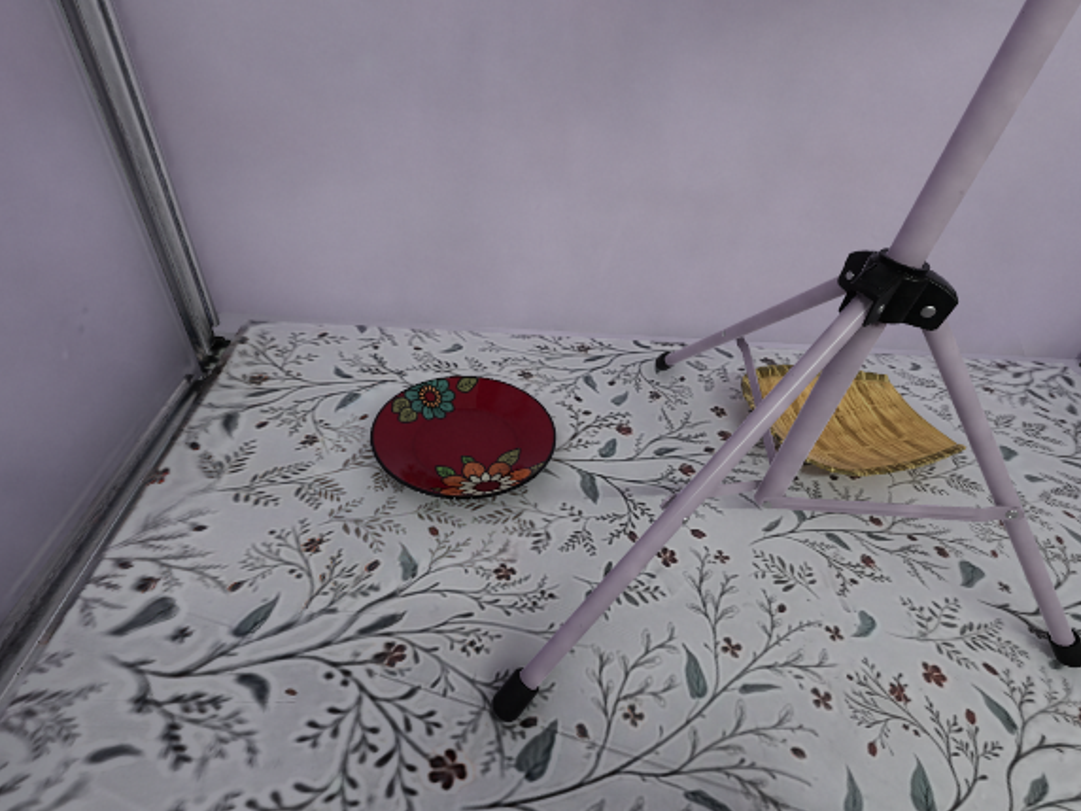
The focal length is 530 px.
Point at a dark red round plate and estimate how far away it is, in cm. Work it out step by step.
Location: (477, 441)
Opposite edges: (370, 438), (557, 438)
Apparent size = 557 - 370 = 187 px
Physical size: about 15.6 cm
Distance from the camera = focal length * physical size / apparent size = 530 * 15.6 / 187 = 44.2 cm
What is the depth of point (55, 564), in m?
0.375
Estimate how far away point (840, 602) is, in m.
0.401
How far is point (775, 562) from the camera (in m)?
0.421
